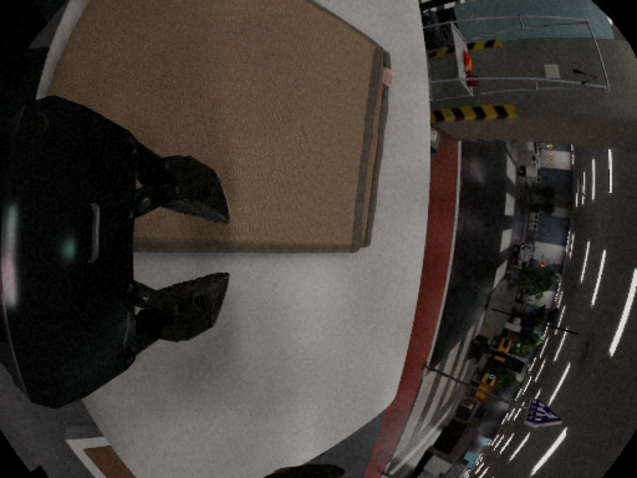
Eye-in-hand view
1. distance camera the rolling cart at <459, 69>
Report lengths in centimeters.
approx. 130.3 cm
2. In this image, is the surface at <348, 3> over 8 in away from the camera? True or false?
true
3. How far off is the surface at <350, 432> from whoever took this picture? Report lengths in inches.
approx. 18.4 in
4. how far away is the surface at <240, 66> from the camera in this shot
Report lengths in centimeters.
approx. 20.3 cm
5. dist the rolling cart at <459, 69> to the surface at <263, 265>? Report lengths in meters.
approx. 1.895 m
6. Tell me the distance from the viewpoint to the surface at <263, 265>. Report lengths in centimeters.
approx. 27.1 cm
